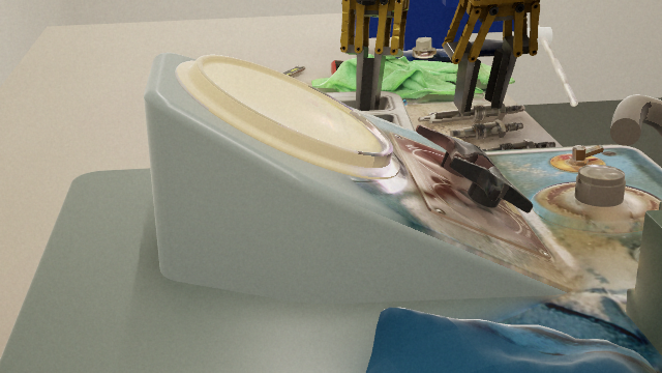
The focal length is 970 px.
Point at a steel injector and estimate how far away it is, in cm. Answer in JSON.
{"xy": [485, 113], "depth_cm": 122.9}
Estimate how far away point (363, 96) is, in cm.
118.5
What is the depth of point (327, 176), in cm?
53.0
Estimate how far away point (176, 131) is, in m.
0.526
